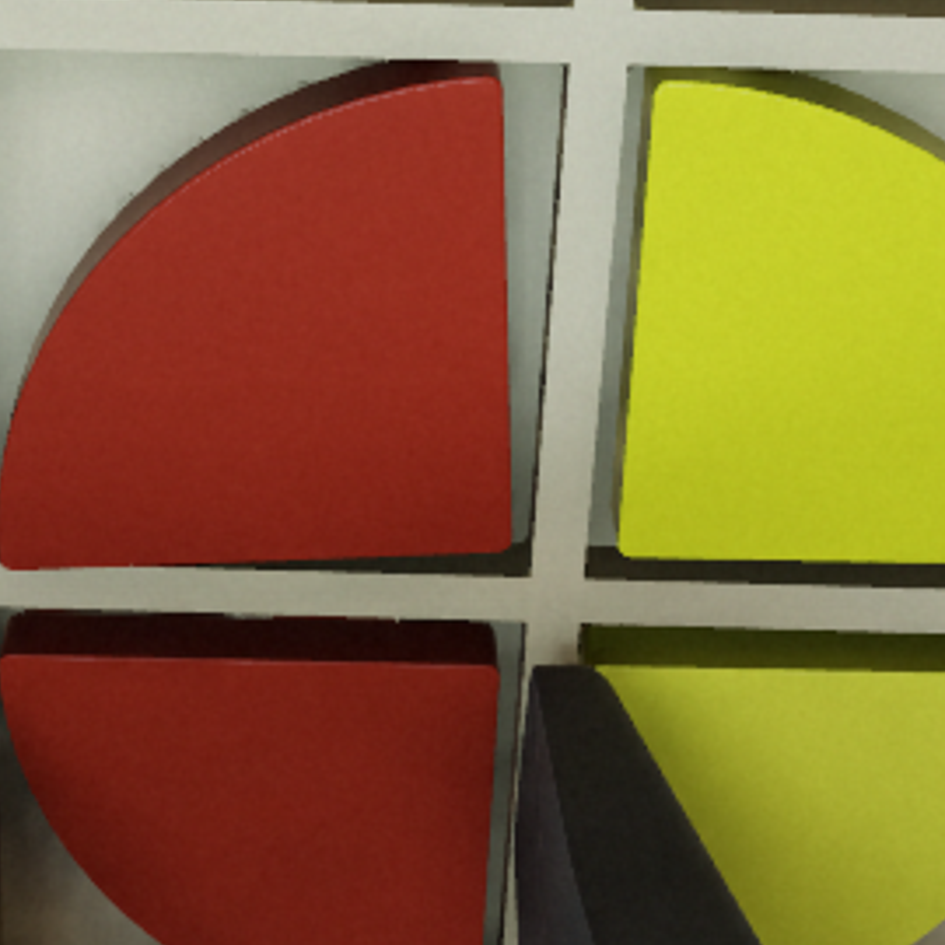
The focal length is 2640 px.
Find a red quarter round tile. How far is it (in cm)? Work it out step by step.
Pixel: (257, 320)
Endpoints: (45, 319), (507, 307)
Span in the image = sqrt((507 - 45)**2 + (319 - 307)**2) = 462 px
True span ~ 2.1 cm
Depth = focal length * true span / span in the image = 2640 * 2.1 / 462 = 12.0 cm
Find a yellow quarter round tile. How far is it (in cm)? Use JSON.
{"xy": [838, 236], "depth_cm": 11.8}
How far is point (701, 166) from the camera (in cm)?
11.7
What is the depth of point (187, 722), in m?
0.131
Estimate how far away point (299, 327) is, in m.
0.121
